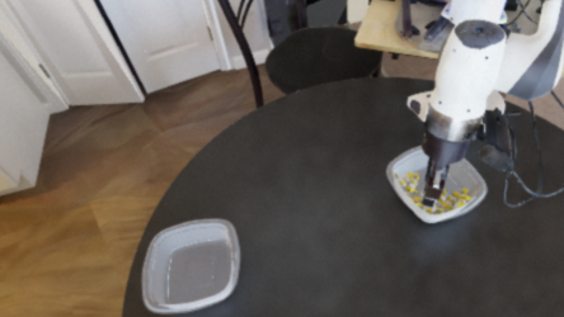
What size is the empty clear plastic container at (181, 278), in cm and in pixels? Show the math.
True size ≈ 18.0 cm
Edge pixels: (142, 269), (239, 263)
Apparent size = √((239 - 142)² + (269 - 263)²) = 97 px
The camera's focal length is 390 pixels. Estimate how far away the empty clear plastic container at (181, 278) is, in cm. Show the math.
Depth = focal length · true size / apparent size = 390 · 18.0 / 97 = 72.4 cm
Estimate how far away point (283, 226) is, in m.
0.809
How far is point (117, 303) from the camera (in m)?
1.479
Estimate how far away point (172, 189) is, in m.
0.896
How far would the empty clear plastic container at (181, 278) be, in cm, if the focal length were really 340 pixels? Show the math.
Depth = focal length · true size / apparent size = 340 · 18.0 / 97 = 63.1 cm
